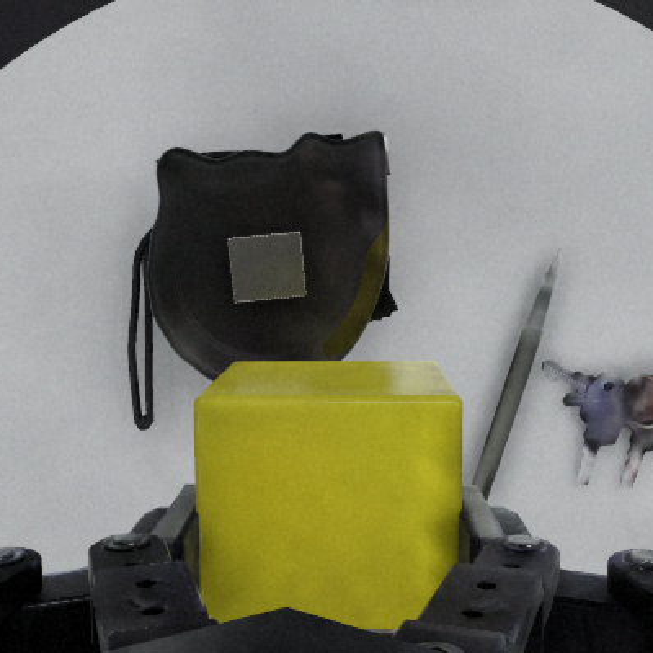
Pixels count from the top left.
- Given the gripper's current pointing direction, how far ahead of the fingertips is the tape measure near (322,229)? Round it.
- 0.06m
